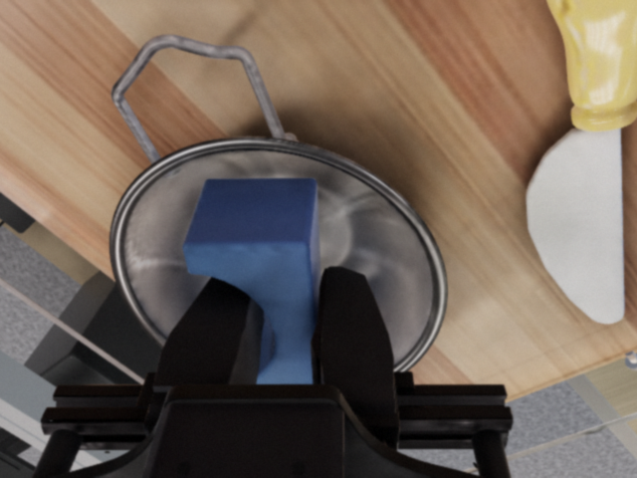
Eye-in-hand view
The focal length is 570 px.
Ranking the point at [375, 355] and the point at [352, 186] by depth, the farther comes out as the point at [352, 186].
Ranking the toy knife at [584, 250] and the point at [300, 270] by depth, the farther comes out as the toy knife at [584, 250].
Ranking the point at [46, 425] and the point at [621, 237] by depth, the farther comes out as the point at [621, 237].
